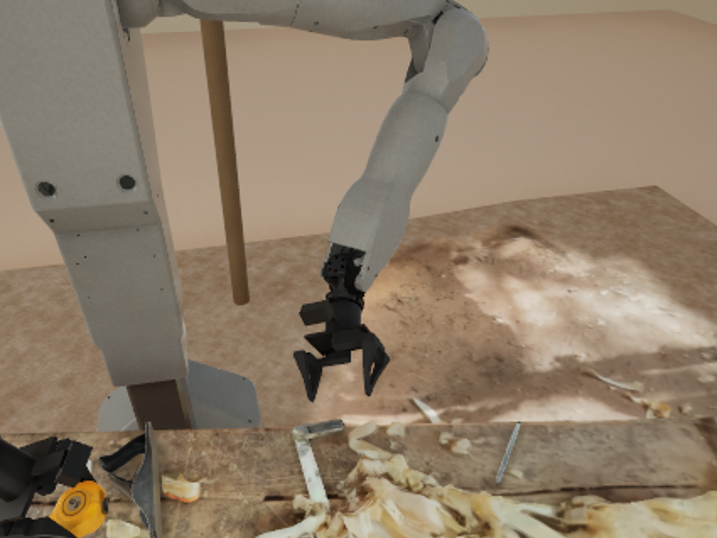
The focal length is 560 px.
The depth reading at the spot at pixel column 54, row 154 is 818 mm.
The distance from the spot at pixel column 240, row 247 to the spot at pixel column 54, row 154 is 1652 mm.
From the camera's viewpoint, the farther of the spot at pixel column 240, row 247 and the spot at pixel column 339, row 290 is the spot at pixel column 240, row 247.
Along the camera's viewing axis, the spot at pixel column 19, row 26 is 727 mm out.
